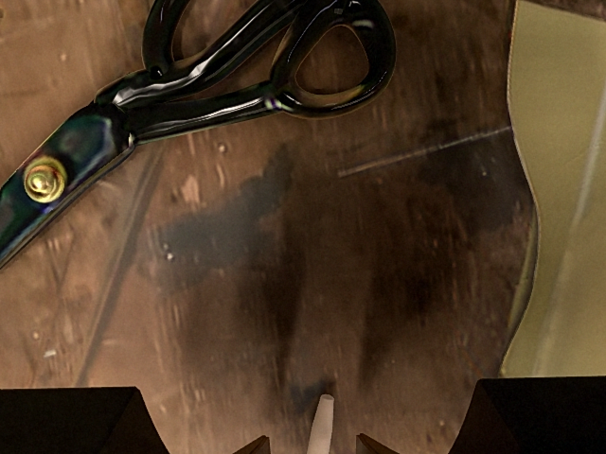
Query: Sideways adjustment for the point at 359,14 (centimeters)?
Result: right: 1.7
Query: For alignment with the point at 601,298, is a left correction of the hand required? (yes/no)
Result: No.
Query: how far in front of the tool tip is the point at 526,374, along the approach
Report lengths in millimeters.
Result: 22
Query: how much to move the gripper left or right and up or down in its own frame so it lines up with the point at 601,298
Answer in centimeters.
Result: right: 11.2, then up: 4.1
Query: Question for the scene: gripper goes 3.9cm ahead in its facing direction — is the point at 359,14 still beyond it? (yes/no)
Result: Yes.
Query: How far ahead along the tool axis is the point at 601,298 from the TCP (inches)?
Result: 1.3
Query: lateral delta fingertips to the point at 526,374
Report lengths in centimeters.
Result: right: 8.4
